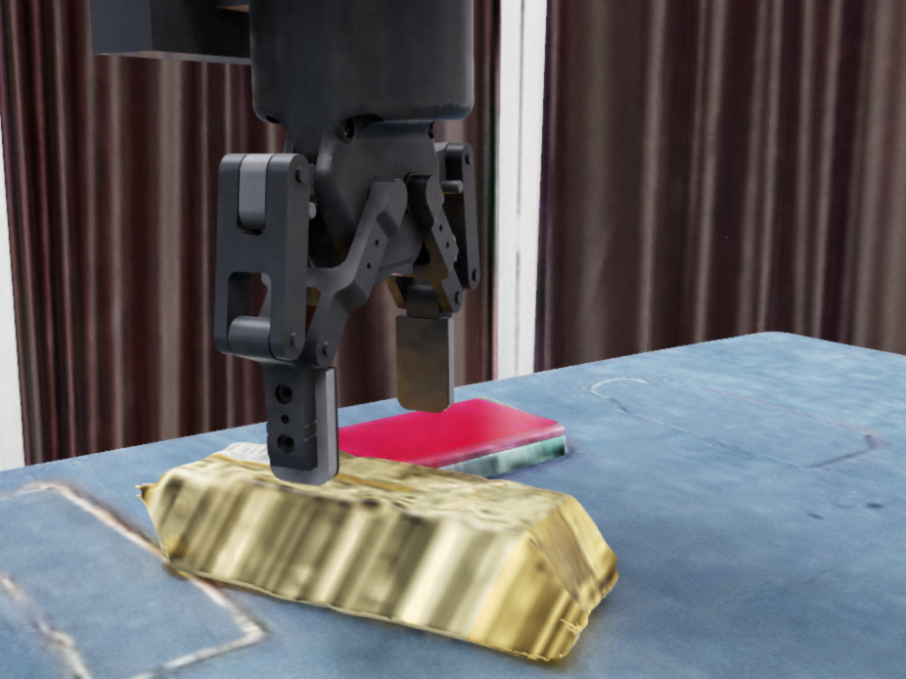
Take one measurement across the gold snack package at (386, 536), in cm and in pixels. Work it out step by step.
Actual size ≈ 16.9 cm
Opposite edges: (158, 481), (609, 591)
Apparent size = √((609 - 158)² + (591 - 481)²) = 464 px
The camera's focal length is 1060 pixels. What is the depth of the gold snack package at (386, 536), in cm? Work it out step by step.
Depth = focal length · actual size / apparent size = 1060 · 16.9 / 464 = 38.6 cm
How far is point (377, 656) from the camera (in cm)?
34.3
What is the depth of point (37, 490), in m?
0.499
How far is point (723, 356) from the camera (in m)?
0.749
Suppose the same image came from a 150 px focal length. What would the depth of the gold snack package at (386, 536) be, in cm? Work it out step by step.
Depth = focal length · actual size / apparent size = 150 · 16.9 / 464 = 5.5 cm
